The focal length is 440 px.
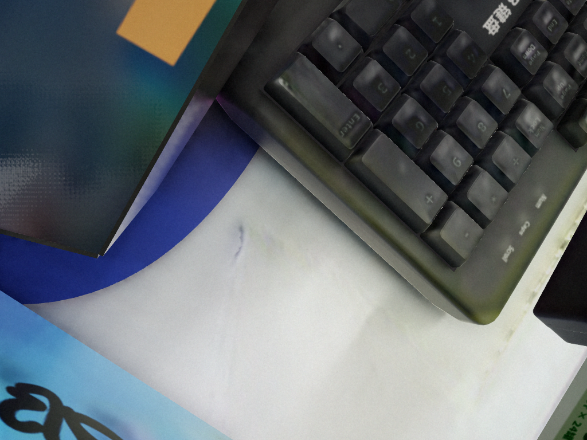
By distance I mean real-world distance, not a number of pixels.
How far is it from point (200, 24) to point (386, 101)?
0.334ft

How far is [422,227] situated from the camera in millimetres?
161

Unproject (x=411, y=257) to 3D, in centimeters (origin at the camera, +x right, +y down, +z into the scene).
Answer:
(4.4, 1.4, 16.5)

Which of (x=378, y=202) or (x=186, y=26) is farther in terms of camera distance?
(x=378, y=202)

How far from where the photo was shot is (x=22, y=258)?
15.1 cm

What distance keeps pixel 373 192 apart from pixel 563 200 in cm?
8.9

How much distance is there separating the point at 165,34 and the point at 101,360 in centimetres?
8.7

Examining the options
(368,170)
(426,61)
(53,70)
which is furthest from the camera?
(426,61)

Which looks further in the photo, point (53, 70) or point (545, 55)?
point (545, 55)

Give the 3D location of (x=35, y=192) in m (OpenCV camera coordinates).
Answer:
(-0.041, -0.004, 0.071)

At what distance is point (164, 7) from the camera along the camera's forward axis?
0.230 ft

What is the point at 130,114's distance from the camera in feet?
0.235

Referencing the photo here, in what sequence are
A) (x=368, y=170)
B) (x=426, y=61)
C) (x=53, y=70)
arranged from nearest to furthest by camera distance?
(x=53, y=70), (x=368, y=170), (x=426, y=61)

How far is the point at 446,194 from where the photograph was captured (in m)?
0.163

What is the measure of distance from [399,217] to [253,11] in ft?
0.297

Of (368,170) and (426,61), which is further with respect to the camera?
(426,61)

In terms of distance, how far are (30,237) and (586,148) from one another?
21.4 centimetres

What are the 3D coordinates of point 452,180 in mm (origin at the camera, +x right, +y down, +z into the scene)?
(59, -15, 164)

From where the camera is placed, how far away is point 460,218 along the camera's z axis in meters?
0.163

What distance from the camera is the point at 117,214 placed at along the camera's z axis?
0.241 feet

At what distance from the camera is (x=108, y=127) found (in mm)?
71

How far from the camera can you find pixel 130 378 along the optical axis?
118 millimetres

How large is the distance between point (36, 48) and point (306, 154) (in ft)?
0.329
